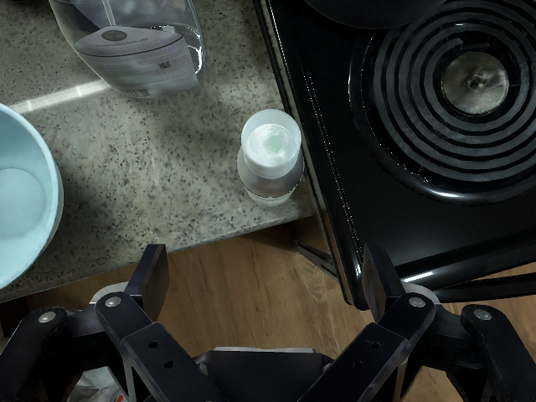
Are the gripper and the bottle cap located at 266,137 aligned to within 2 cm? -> No
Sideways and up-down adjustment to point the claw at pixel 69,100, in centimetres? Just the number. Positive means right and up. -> (-21.8, +1.4)
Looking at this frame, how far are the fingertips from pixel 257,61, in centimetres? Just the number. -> 31.1
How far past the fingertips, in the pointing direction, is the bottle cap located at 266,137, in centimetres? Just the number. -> 5.7
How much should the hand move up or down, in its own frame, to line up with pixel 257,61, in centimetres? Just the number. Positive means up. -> +5.2
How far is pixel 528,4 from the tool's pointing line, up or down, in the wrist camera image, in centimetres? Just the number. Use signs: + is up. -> +10.9
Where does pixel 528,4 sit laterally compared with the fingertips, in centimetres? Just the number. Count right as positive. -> +25.8
